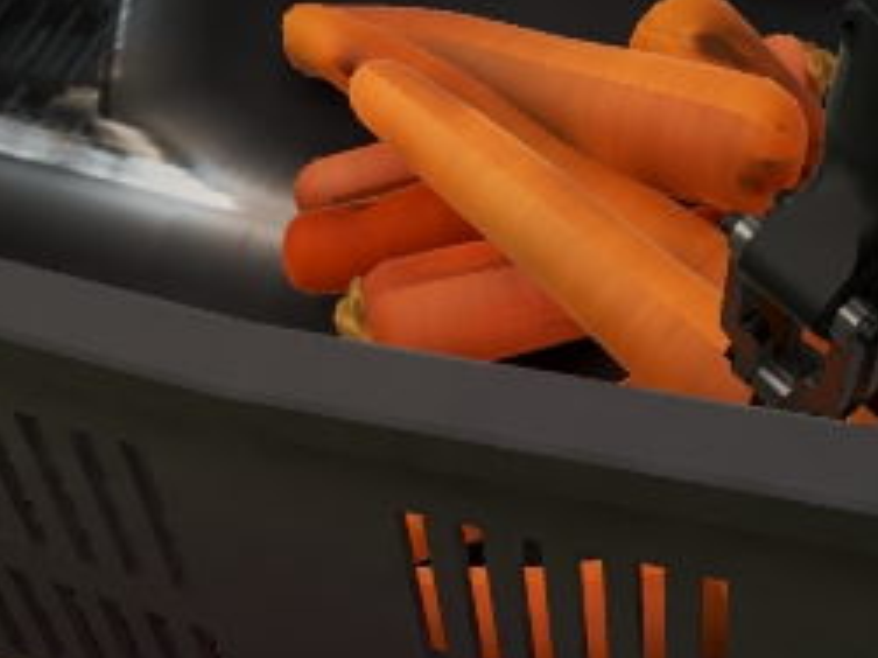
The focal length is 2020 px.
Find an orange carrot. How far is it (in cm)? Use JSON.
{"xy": [466, 173], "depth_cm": 59.0}
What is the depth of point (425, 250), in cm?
65.0
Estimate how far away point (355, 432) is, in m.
0.39
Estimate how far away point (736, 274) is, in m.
0.46
